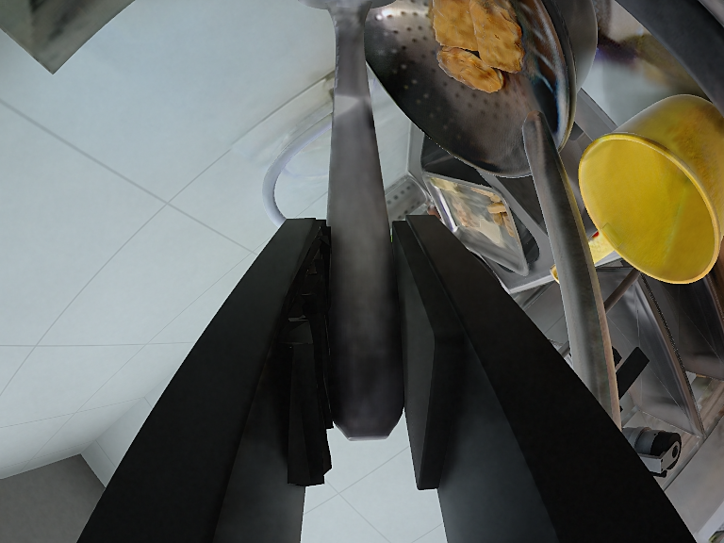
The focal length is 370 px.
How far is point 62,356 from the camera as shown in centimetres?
62.8

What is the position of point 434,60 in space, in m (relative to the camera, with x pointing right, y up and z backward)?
(0.085, 0.249, -0.390)

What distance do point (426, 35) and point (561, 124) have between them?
212mm

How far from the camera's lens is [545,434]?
0.022 meters

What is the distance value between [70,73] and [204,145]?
248 millimetres

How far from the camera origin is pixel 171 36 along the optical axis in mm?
303

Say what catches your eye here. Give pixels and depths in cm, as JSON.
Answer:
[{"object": "fried fritter", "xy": [495, 18], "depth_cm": 24.2}, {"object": "white tap", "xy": [301, 142], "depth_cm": 58.7}]

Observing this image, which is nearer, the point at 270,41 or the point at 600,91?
the point at 600,91

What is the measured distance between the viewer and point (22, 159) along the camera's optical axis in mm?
273

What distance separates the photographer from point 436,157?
40.25 inches

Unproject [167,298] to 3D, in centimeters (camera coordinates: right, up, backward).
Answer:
(-45.8, -6.3, -80.0)

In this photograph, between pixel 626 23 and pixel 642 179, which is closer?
pixel 626 23

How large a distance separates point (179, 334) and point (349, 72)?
112.1cm

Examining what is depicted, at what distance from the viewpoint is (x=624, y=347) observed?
1124 millimetres

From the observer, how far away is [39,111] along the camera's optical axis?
25.1cm

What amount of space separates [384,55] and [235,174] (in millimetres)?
328

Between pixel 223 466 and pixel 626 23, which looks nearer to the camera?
pixel 223 466

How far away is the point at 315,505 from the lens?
51.00 inches
